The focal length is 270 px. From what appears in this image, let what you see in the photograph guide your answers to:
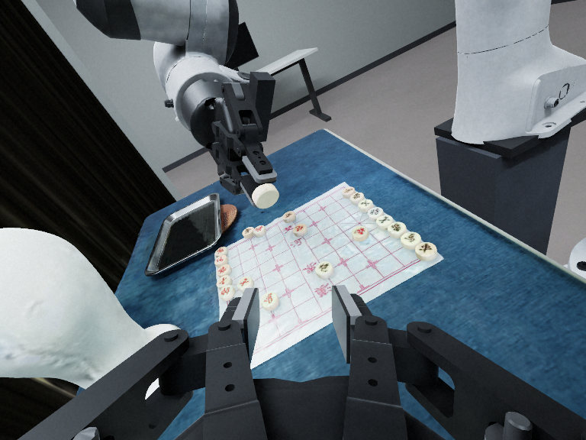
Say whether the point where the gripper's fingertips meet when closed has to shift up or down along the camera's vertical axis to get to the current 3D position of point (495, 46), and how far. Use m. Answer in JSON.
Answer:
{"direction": "up", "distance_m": 0.292}

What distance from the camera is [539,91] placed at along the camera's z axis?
40.2 cm

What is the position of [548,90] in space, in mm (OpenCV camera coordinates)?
(384, -194, 409)

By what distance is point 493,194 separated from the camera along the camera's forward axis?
48.2 cm

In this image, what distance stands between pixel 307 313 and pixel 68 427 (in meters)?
0.30

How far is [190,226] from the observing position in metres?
0.66

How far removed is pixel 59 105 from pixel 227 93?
81.2 cm

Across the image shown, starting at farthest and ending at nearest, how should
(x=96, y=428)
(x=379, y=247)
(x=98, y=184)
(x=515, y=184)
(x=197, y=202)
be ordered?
(x=98, y=184) > (x=197, y=202) > (x=515, y=184) > (x=379, y=247) > (x=96, y=428)

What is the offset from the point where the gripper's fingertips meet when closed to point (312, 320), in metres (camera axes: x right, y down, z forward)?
(0.022, 0.076, 0.188)

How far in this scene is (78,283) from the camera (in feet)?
0.83

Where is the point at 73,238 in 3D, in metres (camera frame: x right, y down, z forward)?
(-0.546, 0.047, 0.680)

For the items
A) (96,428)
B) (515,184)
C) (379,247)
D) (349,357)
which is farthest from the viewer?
(515,184)

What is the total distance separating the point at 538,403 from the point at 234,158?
0.981ft

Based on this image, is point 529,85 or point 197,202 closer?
point 529,85

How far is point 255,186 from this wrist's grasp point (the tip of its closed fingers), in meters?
0.17

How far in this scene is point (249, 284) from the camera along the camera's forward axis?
414mm

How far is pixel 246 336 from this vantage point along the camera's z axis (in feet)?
0.38

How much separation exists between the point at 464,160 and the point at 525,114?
11.1 centimetres

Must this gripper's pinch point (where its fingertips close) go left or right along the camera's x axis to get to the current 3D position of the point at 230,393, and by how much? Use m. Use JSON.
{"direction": "left", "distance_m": 0.017}

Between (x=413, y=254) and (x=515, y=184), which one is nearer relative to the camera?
(x=413, y=254)

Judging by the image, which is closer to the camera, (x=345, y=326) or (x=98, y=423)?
(x=98, y=423)

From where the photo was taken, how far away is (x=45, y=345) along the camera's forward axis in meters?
0.23

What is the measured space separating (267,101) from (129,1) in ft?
0.57

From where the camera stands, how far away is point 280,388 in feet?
0.25

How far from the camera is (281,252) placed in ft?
1.50

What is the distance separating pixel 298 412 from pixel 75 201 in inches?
34.38

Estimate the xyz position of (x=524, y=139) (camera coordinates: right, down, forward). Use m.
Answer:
(0.359, -0.125, 0.423)
